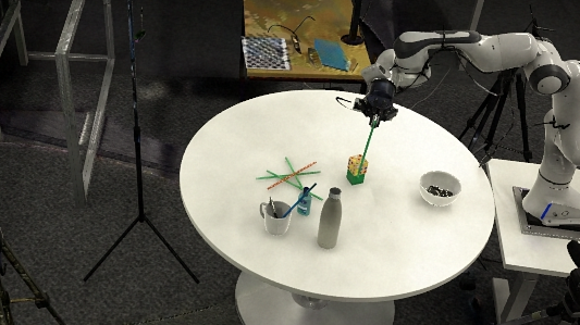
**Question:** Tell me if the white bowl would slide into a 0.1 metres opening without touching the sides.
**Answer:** No.

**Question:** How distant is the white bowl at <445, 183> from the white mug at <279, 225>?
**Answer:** Best guess: 0.70 metres.

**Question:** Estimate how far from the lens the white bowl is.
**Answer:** It's about 2.71 metres away.

